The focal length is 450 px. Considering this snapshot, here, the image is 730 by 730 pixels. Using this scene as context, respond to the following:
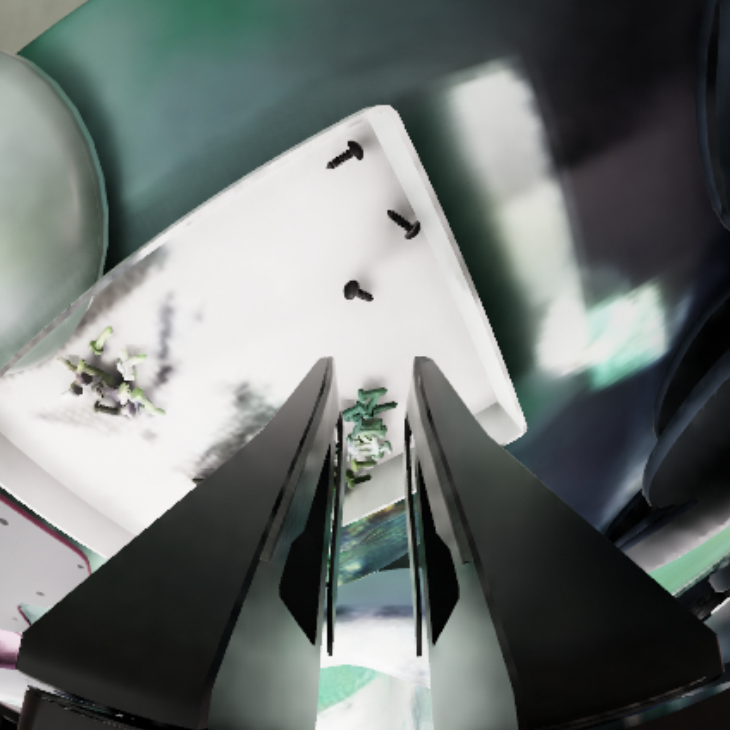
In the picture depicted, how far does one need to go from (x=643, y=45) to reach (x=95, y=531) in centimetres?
25.4

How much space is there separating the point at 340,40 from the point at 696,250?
154mm

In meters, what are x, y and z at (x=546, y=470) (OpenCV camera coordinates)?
(0.087, 0.052, 0.199)

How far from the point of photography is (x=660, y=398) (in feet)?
0.593

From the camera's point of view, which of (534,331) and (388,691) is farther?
(388,691)

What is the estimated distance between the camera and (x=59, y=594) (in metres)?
0.183

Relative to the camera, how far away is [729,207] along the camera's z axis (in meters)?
0.076

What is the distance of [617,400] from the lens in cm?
18.1

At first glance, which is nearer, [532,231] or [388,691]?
[532,231]

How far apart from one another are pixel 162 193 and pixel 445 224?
0.068 m

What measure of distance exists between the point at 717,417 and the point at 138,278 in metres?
0.194

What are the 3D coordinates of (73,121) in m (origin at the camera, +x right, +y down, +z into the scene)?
(-0.066, -0.053, 0.075)

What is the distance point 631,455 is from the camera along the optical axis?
216mm

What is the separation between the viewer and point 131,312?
0.359 ft

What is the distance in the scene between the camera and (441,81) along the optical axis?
9.3cm

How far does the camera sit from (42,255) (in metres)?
0.083

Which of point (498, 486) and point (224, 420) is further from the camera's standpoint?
point (224, 420)

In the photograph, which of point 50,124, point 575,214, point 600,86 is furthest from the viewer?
point 575,214

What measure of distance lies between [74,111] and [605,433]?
23.6 cm

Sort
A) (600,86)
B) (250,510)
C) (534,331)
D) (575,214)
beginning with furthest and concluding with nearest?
(534,331), (575,214), (600,86), (250,510)

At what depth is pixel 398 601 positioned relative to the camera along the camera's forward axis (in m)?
0.187

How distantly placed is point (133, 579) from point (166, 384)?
95 mm

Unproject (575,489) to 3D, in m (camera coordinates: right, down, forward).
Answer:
(0.114, 0.070, 0.220)
